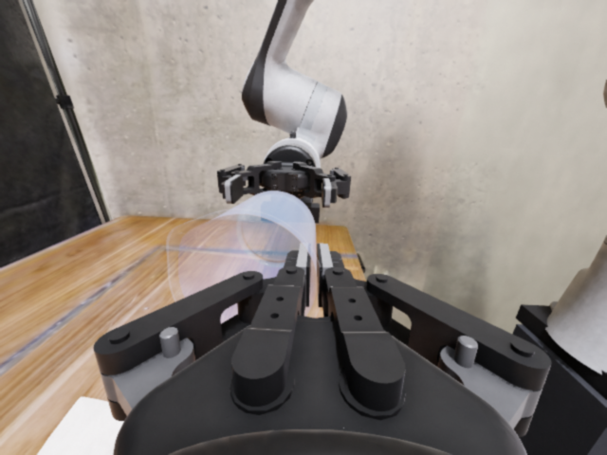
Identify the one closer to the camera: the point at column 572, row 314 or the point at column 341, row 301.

point at column 341, row 301

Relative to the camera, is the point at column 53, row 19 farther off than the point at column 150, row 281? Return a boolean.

true

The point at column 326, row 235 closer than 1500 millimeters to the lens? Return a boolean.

true

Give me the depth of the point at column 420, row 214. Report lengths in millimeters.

783

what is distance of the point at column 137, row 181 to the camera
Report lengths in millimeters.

790

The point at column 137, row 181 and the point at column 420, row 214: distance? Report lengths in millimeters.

893

